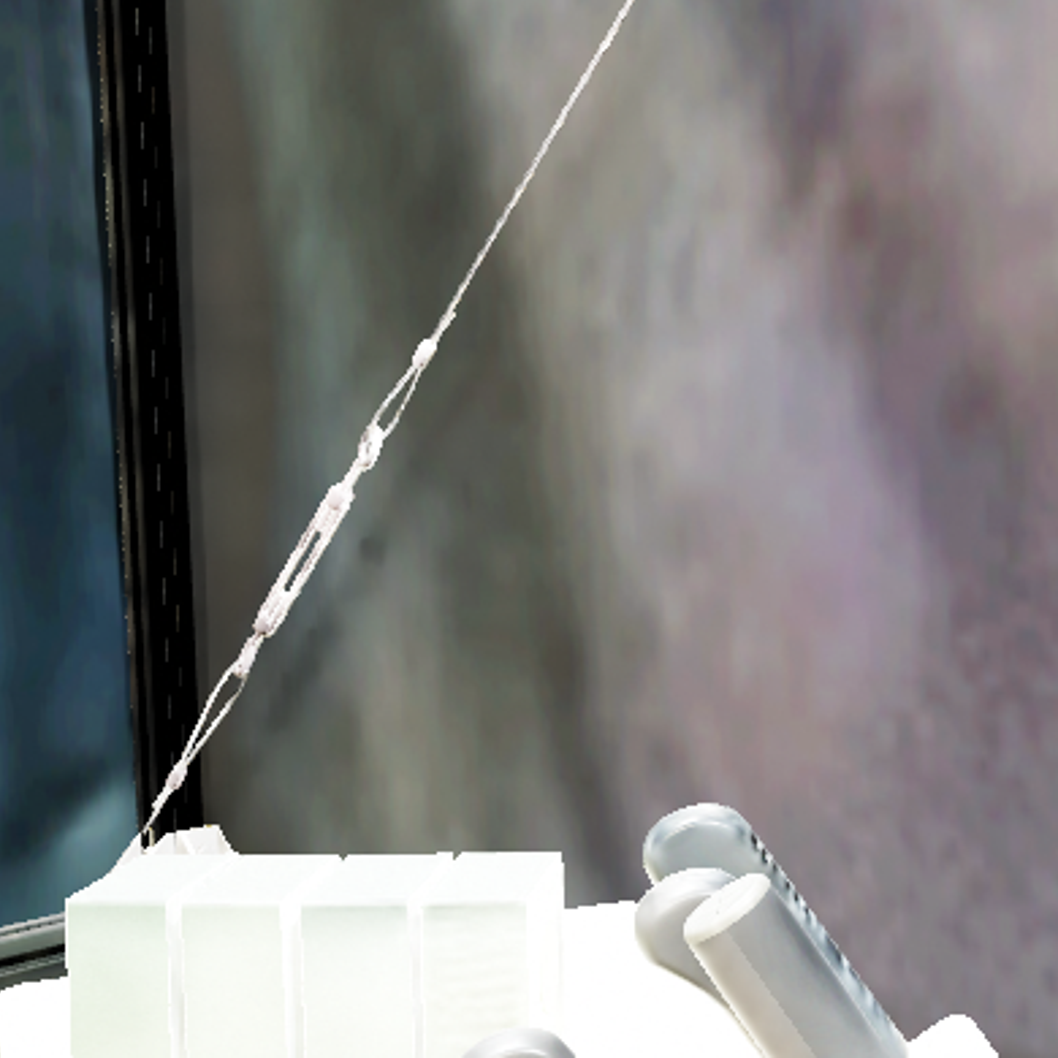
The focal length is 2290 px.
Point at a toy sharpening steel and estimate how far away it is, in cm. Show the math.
Location: (763, 950)
Edges: (739, 1019), (827, 958)
Size in the image = √((827 - 739)² + (1019 - 958)²) = 107 px
Real size ≈ 1.5 cm
Depth = focal length × real size / size in the image = 2290 × 1.5 / 107 = 32.1 cm
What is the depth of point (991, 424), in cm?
63.2
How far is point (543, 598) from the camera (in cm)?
77.9
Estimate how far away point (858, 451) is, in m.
0.669
